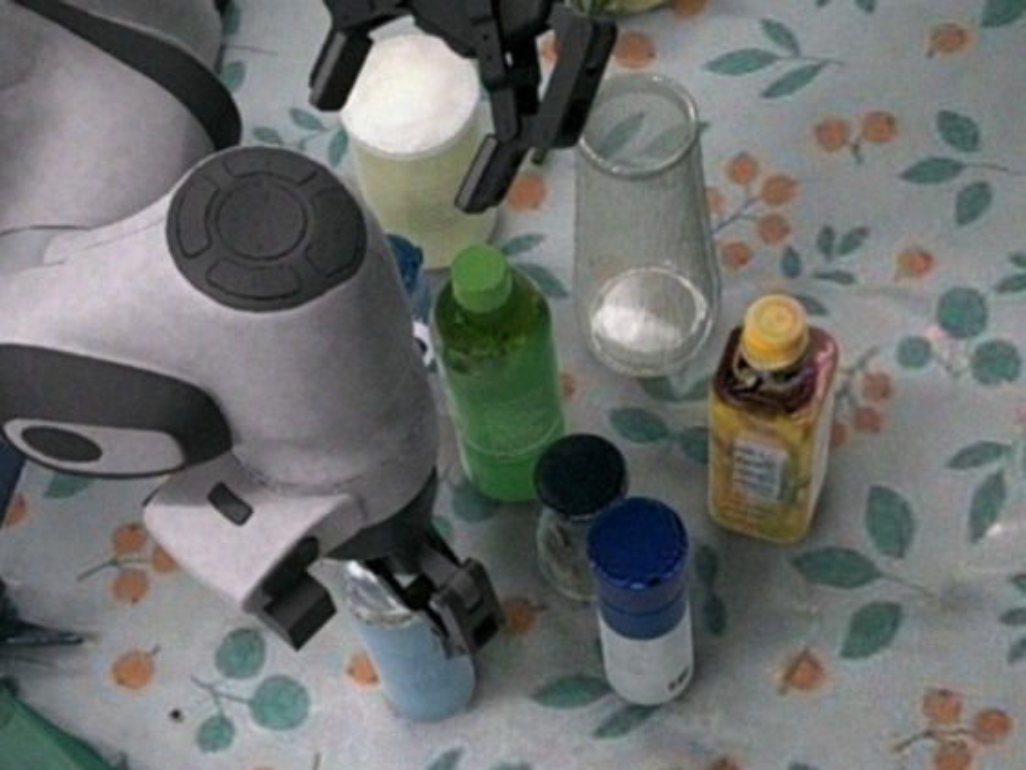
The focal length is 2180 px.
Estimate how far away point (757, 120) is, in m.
1.335
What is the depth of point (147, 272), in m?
0.785
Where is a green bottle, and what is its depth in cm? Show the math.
Position in the image: (497, 373)
Edge pixels: (447, 398), (558, 374)
Apparent span = sqrt((558 - 447)^2 + (398 - 374)^2) = 114 px
Actual span: about 6.0 cm
Distance = focal length * actual span / apparent span = 2180 * 6.0 / 114 = 114.7 cm
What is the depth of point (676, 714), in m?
1.189
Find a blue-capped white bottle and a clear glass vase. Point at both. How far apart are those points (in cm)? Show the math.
Blue-capped white bottle: at (662, 644), depth: about 111.5 cm
Clear glass vase: at (631, 242), depth: about 115.1 cm
Gap across the image: about 21.1 cm
Depth gap = 115.1 - 111.5 = 3.6 cm
Total distance = sqrt(gap across the image^2 + depth gap^2) = sqrt(21.1^2 + 3.6^2) = 21.4 cm
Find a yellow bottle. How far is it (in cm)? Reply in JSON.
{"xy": [761, 404], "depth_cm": 108.4}
